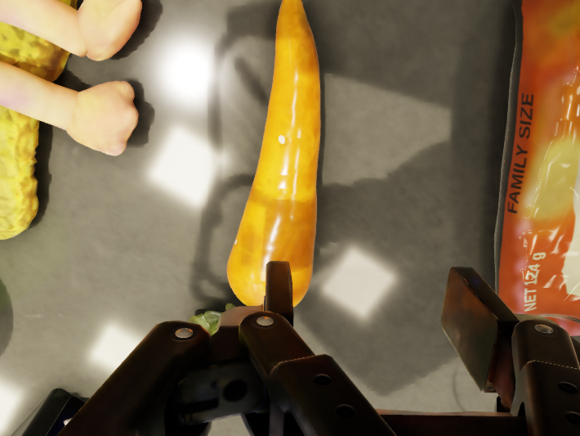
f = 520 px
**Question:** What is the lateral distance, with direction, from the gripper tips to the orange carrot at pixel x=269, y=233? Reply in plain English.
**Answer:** Looks like 3.1 cm left.

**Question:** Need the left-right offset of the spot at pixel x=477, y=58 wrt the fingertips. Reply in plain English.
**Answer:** 6.3 cm right to line up with the spot at pixel x=477, y=58.

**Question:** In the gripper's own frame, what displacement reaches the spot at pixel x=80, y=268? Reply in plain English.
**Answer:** In the gripper's own frame, the offset from the fingertips to the spot at pixel x=80, y=268 is 13.2 cm left, 3.8 cm down and 10.0 cm forward.

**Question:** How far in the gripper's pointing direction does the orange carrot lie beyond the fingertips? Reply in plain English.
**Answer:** The orange carrot is 6.4 cm ahead.

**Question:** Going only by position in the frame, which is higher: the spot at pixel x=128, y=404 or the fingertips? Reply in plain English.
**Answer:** The fingertips are higher in the frame.

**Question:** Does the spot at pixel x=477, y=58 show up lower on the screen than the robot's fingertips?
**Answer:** No.

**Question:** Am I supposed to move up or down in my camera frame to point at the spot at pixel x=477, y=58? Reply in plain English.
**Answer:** Nudge it up.

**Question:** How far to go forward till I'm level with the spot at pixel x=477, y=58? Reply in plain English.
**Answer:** The spot at pixel x=477, y=58 is 10.0 cm ahead.

